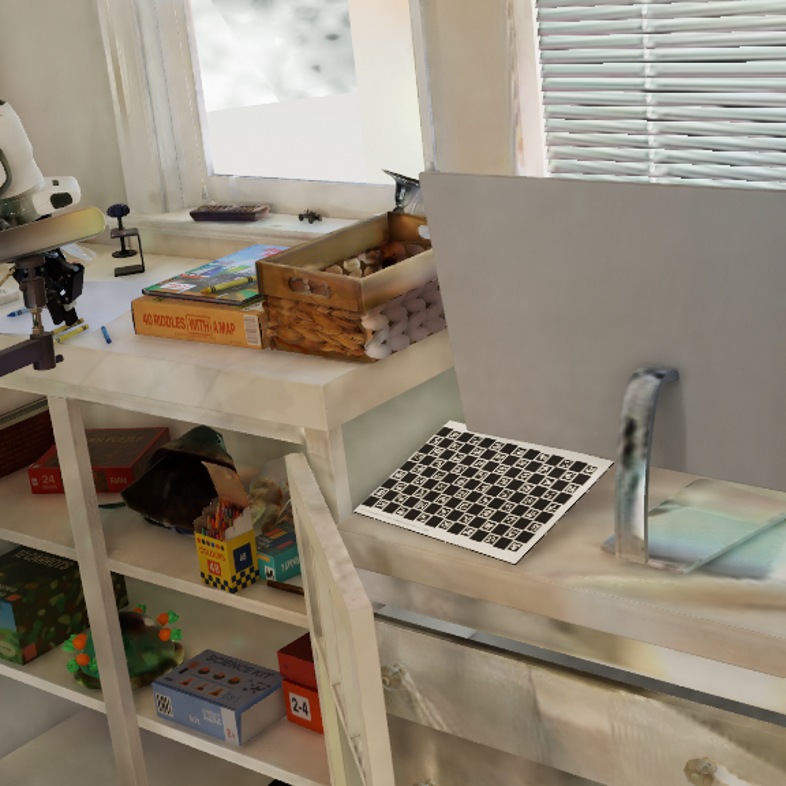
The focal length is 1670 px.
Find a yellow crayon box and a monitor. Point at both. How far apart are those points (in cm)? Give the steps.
Yellow crayon box: pixel (234, 535), depth ≈ 248.3 cm
Monitor: pixel (557, 303), depth ≈ 207.4 cm
Gap in the image plane ≈ 52.0 cm
Depth gap = 248.3 − 207.4 = 40.9 cm
Distance = √(gap in the image plane² + depth gap²) = √(52.0² + 40.9²) = 66.2 cm
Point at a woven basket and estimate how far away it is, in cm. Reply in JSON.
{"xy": [381, 306], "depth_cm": 218.7}
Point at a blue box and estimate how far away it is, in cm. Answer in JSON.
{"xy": [255, 723], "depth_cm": 265.3}
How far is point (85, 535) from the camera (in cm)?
266.1
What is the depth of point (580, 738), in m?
2.04
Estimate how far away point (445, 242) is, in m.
2.17
